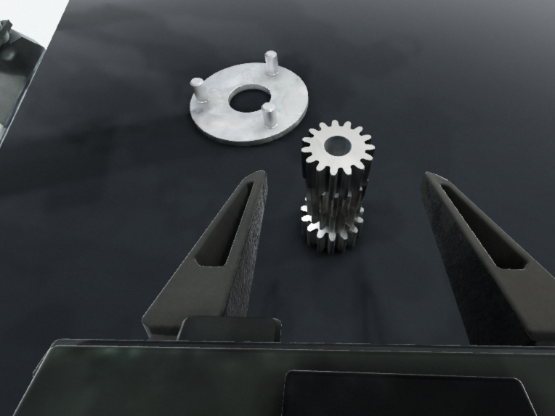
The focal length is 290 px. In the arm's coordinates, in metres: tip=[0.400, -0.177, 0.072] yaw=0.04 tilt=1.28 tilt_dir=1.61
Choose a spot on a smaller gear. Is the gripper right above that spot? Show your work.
Smaller gear: at (324, 152)
Spot straight below the gripper: (331, 275)
Offset right in the image ≈ -0.008 m
Offset up in the image ≈ 0.035 m
Image right, in the arm's axes = (cos(yaw), sin(yaw)) = (cos(0.04), sin(0.04)) = (0.999, 0.040)
Image up, in the arm's axes = (-sin(yaw), cos(yaw)) = (-0.040, 0.999)
Move = offset right × image right + offset up × image up = -0.008 × (0.999, 0.040) + 0.035 × (-0.040, 0.999) = (-0.009, 0.035) m
Target = tip + move = (0.400, -0.177) + (-0.009, 0.035) = (0.391, -0.142) m
Length of the move = √((-0.009)² + 0.035²) = 0.036 m
Lined up (within 0.02 m)? 0.036 ≥ 0.02, so no
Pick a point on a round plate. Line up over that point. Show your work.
Round plate: at (229, 128)
Spot straight below the gripper: (331, 275)
Offset right in the image ≈ -0.107 m
Offset up in the image ≈ 0.153 m
Image right, in the arm's axes = (cos(yaw), sin(yaw)) = (cos(0.04), sin(0.04)) = (0.999, 0.040)
Image up, in the arm's axes = (-sin(yaw), cos(yaw)) = (-0.040, 0.999)
Move = offset right × image right + offset up × image up = -0.107 × (0.999, 0.040) + 0.153 × (-0.040, 0.999) = (-0.113, 0.149) m
Target = tip + move = (0.400, -0.177) + (-0.113, 0.149) = (0.287, -0.028) m
Length of the move = √((-0.113)² + 0.149²) = 0.187 m
Lined up before moving (within 0.02 m)? 0.187 ≥ 0.02, so no
